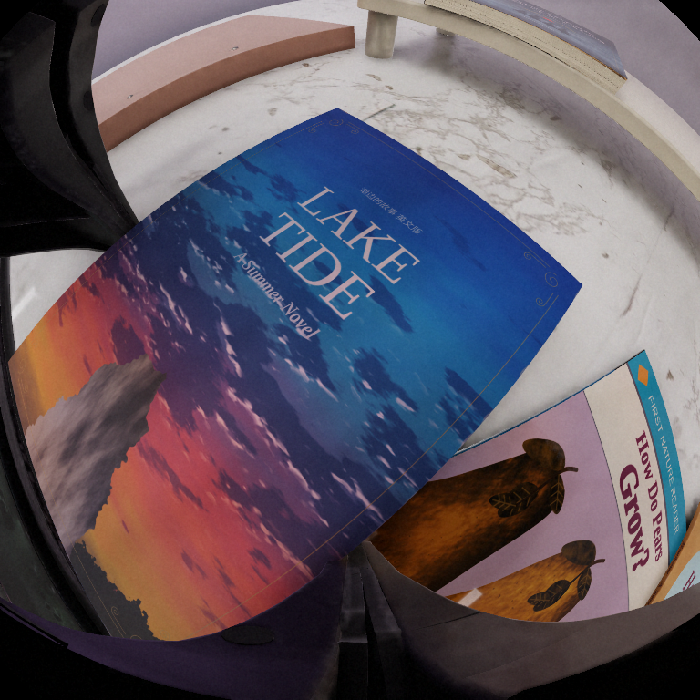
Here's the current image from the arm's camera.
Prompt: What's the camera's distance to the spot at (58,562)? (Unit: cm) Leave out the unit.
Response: 9.2

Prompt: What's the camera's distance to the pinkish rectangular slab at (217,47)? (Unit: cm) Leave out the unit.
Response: 18.2

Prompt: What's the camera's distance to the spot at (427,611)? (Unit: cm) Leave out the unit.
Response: 3.6

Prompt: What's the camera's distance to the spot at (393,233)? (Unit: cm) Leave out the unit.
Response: 10.7

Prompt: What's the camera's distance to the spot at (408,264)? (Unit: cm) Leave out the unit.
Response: 10.2

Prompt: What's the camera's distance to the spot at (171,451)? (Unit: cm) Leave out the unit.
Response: 8.0

